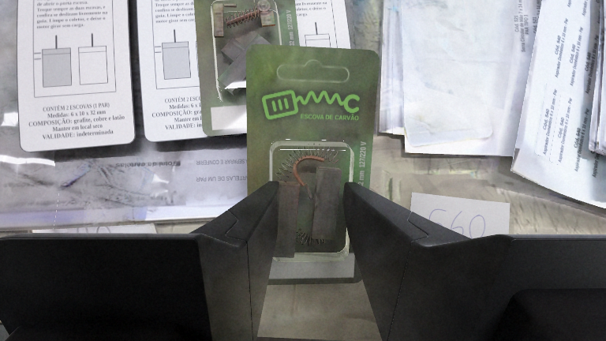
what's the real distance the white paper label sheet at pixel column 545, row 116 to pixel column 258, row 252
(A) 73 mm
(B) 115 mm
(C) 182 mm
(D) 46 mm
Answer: C
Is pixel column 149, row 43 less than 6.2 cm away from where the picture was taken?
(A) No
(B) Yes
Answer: A
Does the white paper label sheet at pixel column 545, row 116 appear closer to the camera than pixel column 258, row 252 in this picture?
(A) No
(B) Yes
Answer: A
